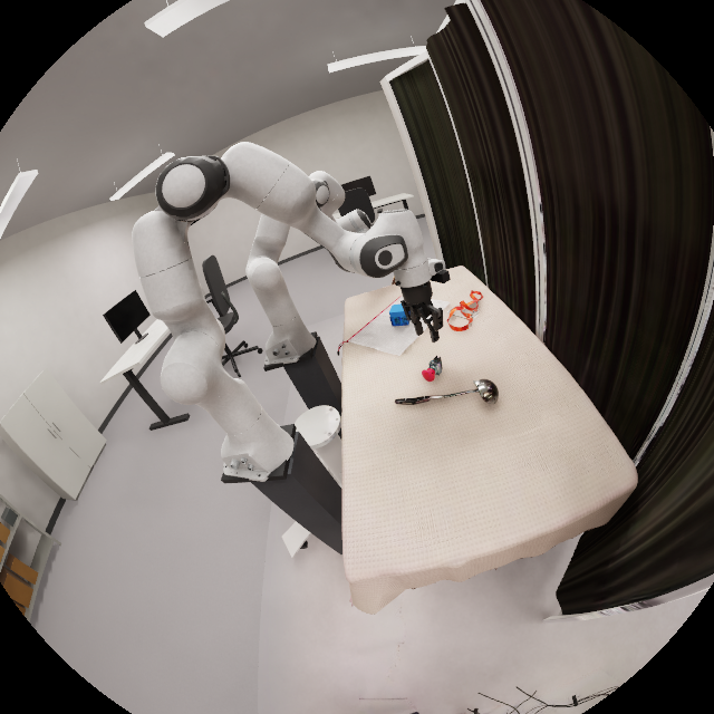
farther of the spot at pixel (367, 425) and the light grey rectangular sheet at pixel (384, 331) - the light grey rectangular sheet at pixel (384, 331)
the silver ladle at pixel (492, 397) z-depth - 24.0 inches
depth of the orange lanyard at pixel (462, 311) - 37.7 inches
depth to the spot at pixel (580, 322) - 25.8 inches
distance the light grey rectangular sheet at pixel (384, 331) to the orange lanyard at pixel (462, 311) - 11.3 inches
